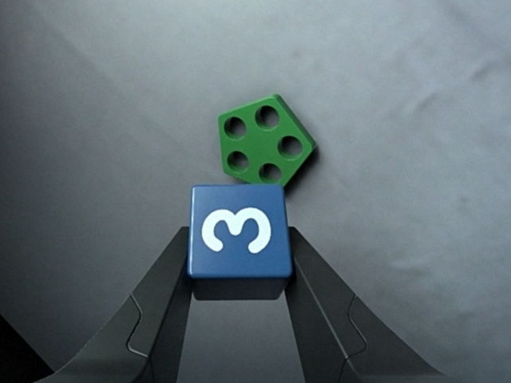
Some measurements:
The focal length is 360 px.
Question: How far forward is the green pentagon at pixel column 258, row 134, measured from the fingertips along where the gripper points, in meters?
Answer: 0.08

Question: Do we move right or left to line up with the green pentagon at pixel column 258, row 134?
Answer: right

